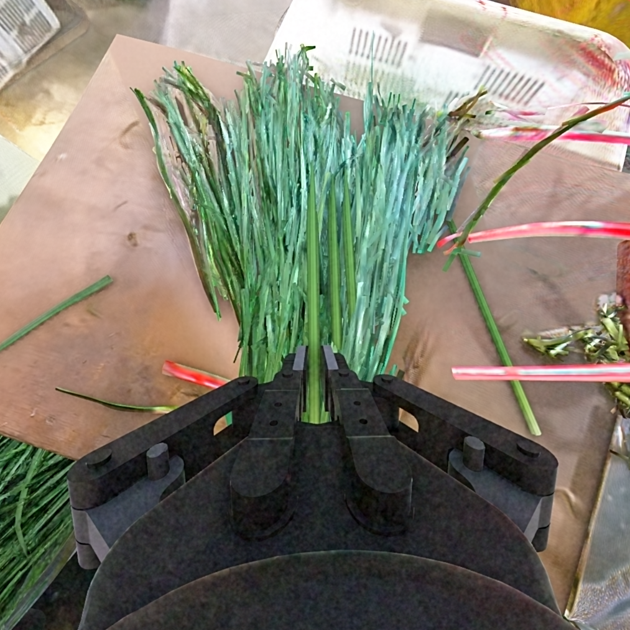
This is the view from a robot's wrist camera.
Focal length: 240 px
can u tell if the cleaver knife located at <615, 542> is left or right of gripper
right
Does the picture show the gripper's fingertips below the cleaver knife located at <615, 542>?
no
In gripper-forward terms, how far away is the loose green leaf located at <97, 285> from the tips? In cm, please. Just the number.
9
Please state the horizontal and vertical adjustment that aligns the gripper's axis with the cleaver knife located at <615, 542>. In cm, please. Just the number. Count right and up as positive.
[25, -17]
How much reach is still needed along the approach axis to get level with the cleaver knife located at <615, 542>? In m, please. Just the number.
0.02
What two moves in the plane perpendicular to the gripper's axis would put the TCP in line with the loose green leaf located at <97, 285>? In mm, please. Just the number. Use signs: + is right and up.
[-203, 39]
